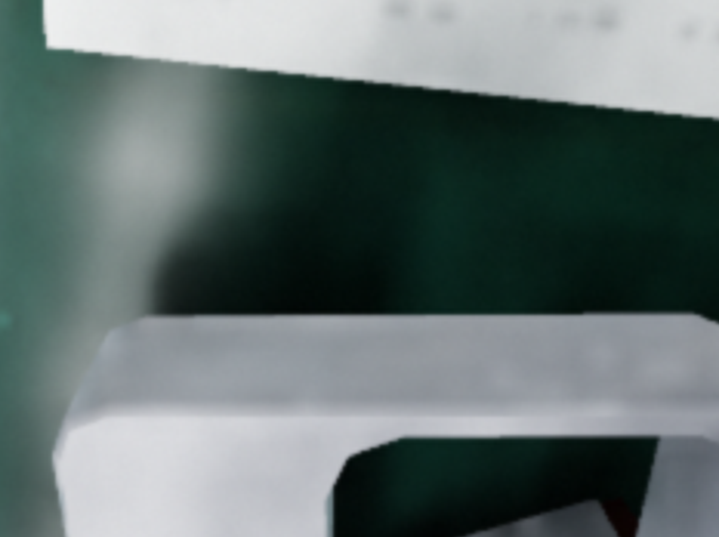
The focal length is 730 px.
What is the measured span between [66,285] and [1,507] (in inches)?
1.52

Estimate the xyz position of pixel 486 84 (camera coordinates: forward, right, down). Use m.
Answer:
(0.083, 0.014, -0.021)

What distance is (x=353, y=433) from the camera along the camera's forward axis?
61 mm

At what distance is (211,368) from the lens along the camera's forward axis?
0.210ft

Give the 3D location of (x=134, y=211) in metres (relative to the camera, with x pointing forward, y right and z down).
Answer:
(0.087, -0.028, -0.007)

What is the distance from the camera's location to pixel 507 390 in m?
0.062

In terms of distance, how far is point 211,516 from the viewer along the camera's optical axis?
6.3 cm

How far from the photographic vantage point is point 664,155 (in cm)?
9.1

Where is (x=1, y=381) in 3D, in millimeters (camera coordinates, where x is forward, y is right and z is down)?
(95, -48, 15)

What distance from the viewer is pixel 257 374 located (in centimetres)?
6.3

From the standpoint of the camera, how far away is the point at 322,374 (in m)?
0.064

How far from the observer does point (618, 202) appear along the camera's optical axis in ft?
0.306

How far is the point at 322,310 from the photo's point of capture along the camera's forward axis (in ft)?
0.312

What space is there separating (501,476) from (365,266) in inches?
1.59
